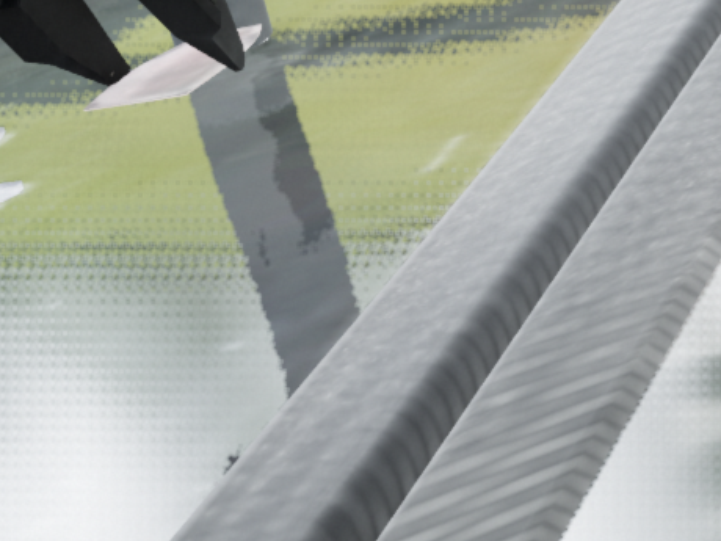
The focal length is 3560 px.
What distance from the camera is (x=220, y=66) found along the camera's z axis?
920 mm

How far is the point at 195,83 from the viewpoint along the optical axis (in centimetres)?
90.8

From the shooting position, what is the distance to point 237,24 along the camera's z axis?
1193 millimetres

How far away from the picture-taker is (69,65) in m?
0.916

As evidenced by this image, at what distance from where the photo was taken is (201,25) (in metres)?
0.890

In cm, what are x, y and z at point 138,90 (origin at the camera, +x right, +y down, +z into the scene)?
(-5.7, -4.6, 91.8)

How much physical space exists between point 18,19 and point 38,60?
0.069 ft

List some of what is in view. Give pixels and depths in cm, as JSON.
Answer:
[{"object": "small pale pink rectangle", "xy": [143, 80], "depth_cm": 92.7}]

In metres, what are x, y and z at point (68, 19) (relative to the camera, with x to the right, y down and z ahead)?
(-0.075, -0.064, 0.911)

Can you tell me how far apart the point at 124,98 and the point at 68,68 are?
0.057ft

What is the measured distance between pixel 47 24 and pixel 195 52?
2.27 inches

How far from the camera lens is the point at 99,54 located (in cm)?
92.5

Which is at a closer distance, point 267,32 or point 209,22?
point 209,22

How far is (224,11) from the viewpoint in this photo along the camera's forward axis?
2.991 feet

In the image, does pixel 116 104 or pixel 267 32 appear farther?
pixel 267 32

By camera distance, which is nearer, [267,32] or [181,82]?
[181,82]

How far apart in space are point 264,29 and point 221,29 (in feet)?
0.963

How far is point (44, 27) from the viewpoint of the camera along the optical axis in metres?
0.898
